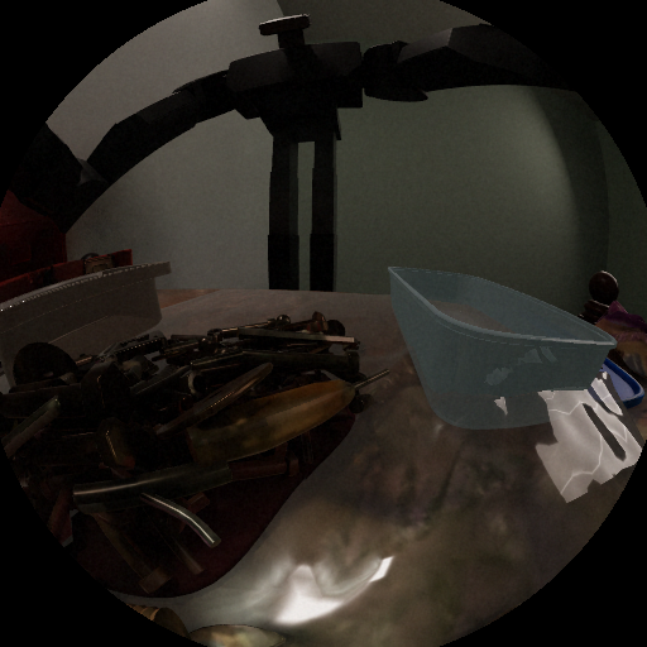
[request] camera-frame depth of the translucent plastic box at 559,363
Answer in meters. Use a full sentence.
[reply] The z-distance from the camera to the translucent plastic box at 559,363 is 0.052 meters.
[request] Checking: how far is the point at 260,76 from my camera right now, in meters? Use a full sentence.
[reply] In camera coordinates, the point at 260,76 has a depth of 0.253 meters.
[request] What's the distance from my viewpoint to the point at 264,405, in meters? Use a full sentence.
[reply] Seen from the camera, the point at 264,405 lies at a depth of 0.048 meters.
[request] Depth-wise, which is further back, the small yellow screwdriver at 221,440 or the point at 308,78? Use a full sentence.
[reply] As for the small yellow screwdriver at 221,440 and the point at 308,78, the farther away is the point at 308,78.
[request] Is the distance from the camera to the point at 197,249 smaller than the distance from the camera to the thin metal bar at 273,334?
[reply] nope
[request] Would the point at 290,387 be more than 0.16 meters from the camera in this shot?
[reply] nope
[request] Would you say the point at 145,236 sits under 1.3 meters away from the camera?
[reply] yep
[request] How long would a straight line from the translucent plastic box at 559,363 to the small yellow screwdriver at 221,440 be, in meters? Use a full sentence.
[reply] The distance from the translucent plastic box at 559,363 to the small yellow screwdriver at 221,440 is 0.102 meters.
